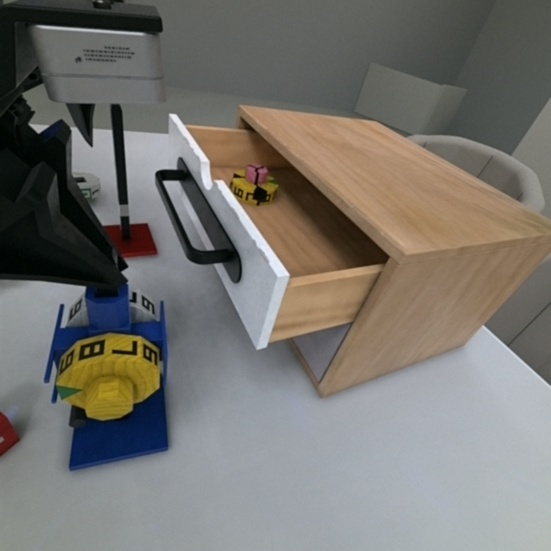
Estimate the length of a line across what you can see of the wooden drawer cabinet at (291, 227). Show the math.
Real size: about 45.1 cm
Edge pixels: (168, 158), (476, 331)
Size in the image = sqrt((476 - 168)^2 + (331 - 158)^2) = 353 px
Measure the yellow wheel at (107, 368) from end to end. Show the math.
Real size: about 5.5 cm
Edge pixels: (107, 333), (107, 419)
Size in the image = 419 - 333 = 86 px
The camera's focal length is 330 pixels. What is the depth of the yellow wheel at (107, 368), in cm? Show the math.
Distance = focal length * real size / size in the image = 330 * 5.5 / 86 = 21.1 cm
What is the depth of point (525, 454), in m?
0.38
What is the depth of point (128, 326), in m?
0.22
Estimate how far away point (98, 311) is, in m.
0.20
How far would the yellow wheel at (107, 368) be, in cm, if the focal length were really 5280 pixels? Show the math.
Distance = focal length * real size / size in the image = 5280 * 5.5 / 86 = 337.7 cm
